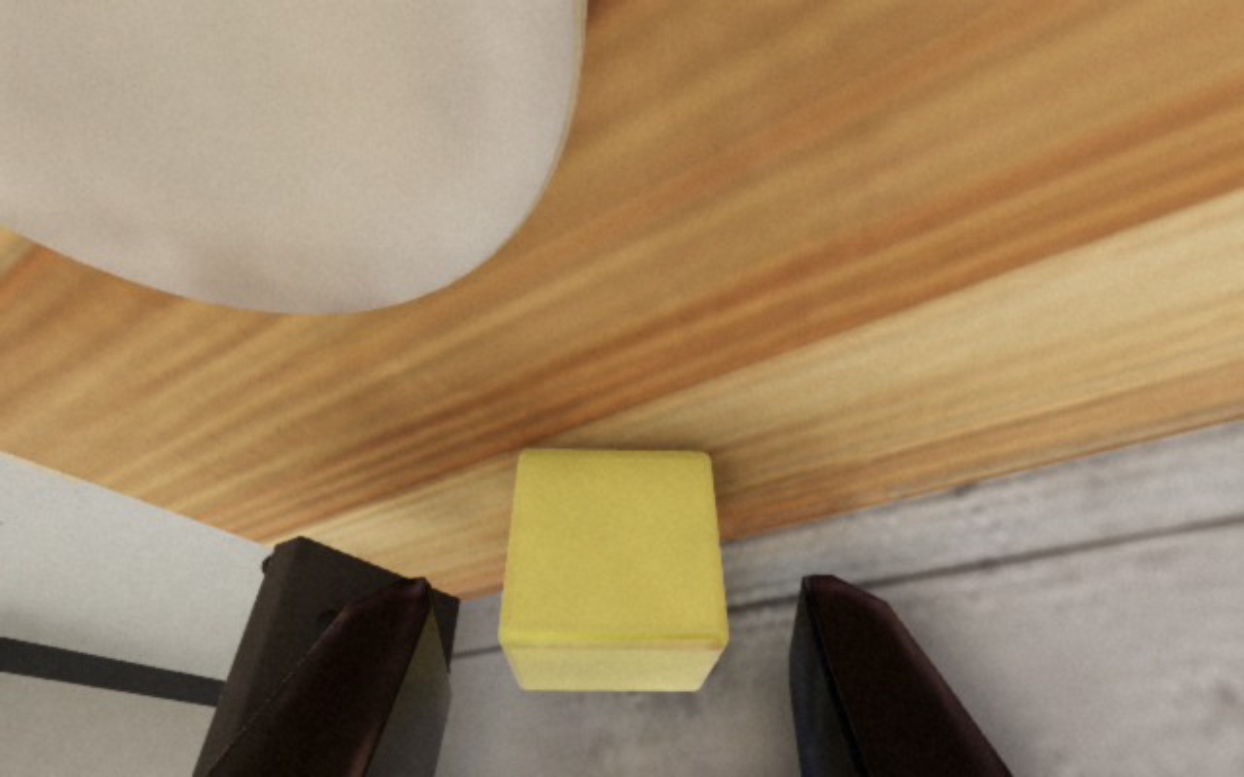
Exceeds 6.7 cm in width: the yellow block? no
